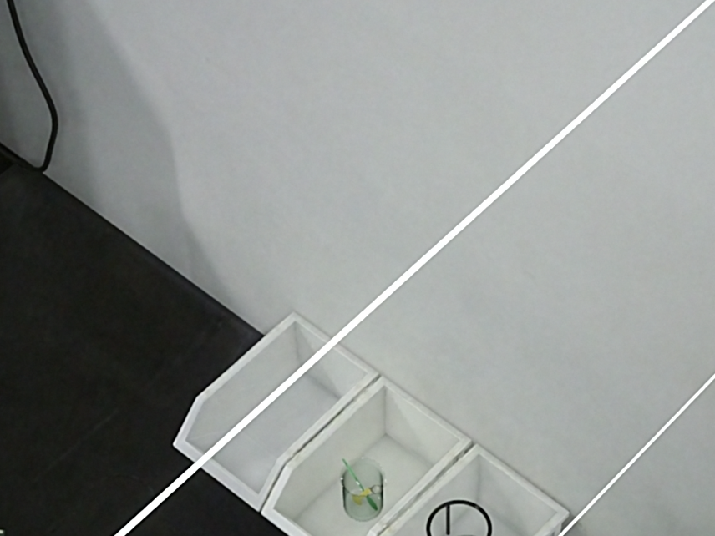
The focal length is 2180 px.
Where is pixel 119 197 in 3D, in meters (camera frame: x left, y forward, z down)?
(0.341, 3.143, -0.101)

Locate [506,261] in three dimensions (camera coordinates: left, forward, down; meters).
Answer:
(-0.171, 2.493, -0.007)

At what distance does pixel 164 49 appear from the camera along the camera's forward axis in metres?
2.755

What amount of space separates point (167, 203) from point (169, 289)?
0.161 metres

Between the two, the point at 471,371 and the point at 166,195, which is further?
the point at 166,195

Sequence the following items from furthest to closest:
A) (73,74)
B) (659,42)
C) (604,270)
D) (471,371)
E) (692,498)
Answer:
1. (73,74)
2. (471,371)
3. (692,498)
4. (604,270)
5. (659,42)

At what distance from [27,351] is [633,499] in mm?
932

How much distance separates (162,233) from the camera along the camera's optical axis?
3118 millimetres

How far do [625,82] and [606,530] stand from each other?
31.81 inches

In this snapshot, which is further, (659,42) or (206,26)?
(206,26)

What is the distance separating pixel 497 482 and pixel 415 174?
0.523 meters

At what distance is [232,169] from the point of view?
9.294 ft

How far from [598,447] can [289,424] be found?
0.540 m

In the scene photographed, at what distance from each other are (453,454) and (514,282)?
395 millimetres

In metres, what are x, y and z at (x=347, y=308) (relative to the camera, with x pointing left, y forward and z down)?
(0.013, 2.855, 0.053)

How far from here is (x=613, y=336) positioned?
2.432 meters

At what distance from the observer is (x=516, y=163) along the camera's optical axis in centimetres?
234.6

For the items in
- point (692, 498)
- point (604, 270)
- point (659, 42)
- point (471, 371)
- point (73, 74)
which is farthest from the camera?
point (73, 74)

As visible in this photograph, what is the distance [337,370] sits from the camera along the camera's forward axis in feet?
9.745

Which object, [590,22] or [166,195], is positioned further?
[166,195]

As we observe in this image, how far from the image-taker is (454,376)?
2.763 meters

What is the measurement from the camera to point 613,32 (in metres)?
2.080

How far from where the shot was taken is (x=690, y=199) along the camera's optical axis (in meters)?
2.164
